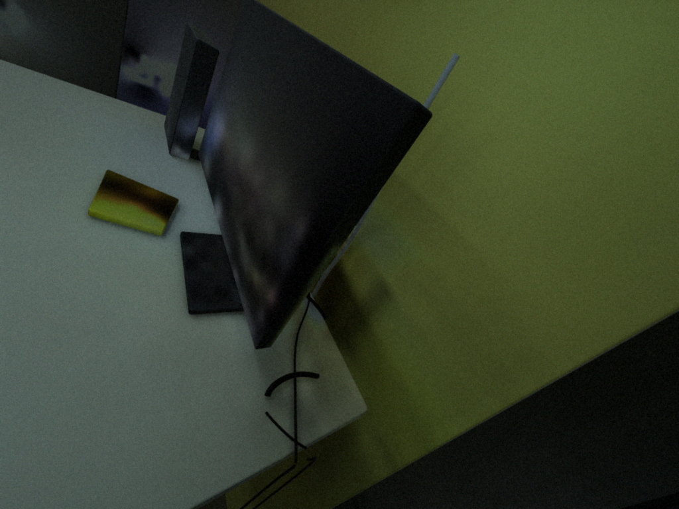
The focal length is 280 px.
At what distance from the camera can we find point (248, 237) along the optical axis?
399 millimetres

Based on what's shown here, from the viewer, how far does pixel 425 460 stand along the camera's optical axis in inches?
29.73

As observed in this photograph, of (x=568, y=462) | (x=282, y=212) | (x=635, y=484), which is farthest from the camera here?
(x=568, y=462)

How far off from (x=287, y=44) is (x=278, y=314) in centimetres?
34.4

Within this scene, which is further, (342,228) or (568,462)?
(568,462)

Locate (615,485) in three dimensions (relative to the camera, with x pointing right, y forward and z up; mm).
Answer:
(487, 492, -408)

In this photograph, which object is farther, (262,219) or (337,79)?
(262,219)

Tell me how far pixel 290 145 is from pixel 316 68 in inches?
3.37

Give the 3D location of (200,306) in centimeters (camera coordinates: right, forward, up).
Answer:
(-20.1, 40.2, -7.5)

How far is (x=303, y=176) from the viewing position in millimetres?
307

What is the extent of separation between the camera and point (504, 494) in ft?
2.011

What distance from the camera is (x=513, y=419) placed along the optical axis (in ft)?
2.012

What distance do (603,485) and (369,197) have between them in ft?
2.284

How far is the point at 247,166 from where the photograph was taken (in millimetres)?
425

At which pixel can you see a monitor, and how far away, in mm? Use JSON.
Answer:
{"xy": [313, 169], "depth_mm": 294}

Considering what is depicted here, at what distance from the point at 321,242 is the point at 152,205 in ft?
1.305

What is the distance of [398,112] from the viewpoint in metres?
0.214

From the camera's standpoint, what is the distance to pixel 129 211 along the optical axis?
462 mm
